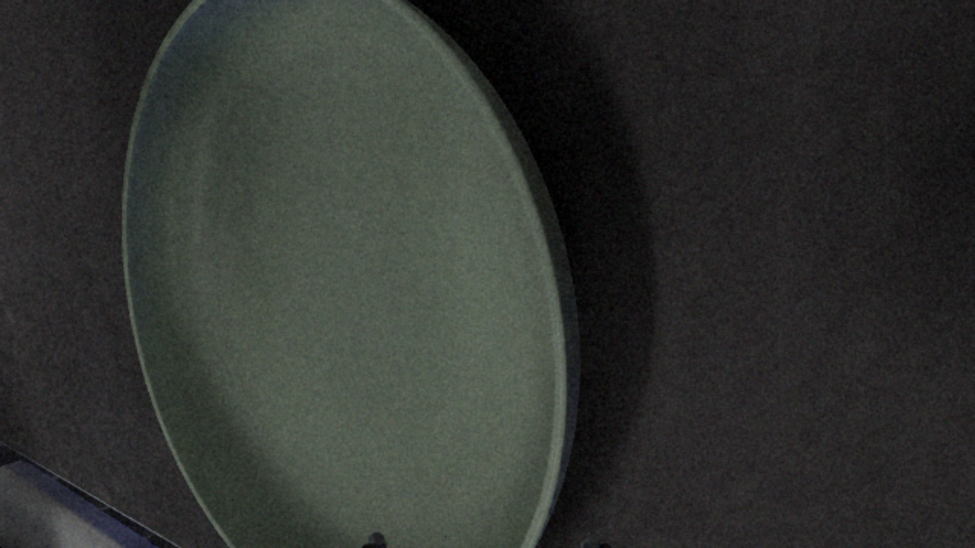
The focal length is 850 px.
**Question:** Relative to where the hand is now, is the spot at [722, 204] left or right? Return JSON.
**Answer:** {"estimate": "right"}

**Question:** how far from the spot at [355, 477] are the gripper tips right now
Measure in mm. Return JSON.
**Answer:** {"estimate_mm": 159}

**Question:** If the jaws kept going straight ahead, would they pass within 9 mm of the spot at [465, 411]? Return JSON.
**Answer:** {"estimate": false}

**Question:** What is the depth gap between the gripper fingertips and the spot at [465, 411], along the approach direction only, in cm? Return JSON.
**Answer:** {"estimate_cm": 11.1}

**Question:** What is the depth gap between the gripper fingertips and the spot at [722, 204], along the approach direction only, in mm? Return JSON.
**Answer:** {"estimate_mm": 67}

